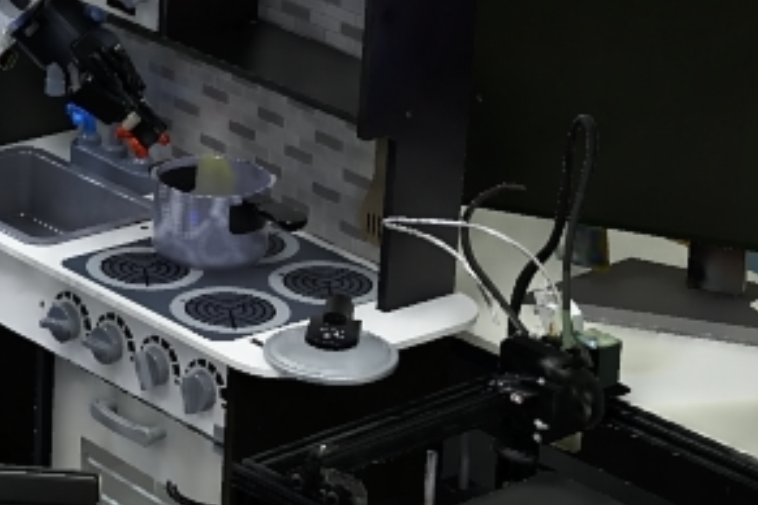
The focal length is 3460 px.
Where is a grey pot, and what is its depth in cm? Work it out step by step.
Location: (217, 206)
Endpoints: (153, 213), (302, 213)
Size in the image = 302 - 153 = 149 px
Real size ≈ 15.7 cm
Depth = focal length · real size / size in the image = 3460 · 15.7 / 149 = 364.6 cm
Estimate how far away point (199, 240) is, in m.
3.467
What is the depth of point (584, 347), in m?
3.237
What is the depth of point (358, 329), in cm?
330.2
